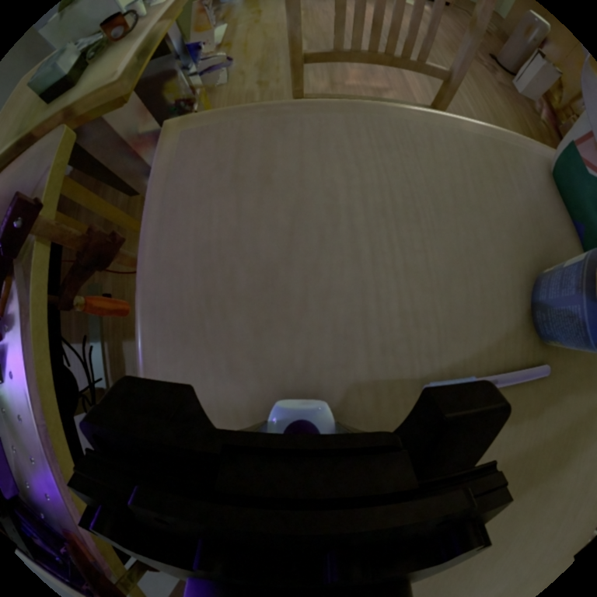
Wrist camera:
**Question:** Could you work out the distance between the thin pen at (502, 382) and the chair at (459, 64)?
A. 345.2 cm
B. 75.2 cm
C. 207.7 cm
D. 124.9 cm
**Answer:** B

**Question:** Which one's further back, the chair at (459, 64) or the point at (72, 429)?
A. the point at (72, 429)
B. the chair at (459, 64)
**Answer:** B

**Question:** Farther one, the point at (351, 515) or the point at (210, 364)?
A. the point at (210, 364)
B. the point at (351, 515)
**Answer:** A

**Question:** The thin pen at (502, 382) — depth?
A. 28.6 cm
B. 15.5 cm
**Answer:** B

